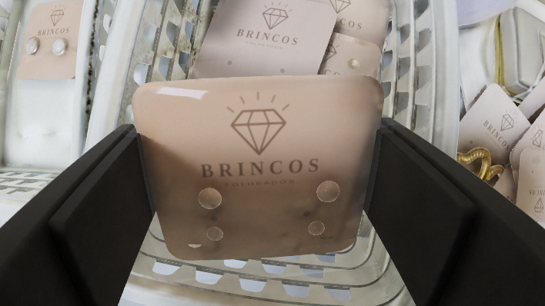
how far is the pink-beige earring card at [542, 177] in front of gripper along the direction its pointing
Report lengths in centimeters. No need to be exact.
approx. 3 centimeters
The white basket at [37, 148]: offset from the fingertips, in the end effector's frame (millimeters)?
126 millimeters left, 27 millimeters down, 76 millimeters forward
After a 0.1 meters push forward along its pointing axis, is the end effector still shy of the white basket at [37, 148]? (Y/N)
N
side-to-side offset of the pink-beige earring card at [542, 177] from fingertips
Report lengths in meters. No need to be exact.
0.17 meters right
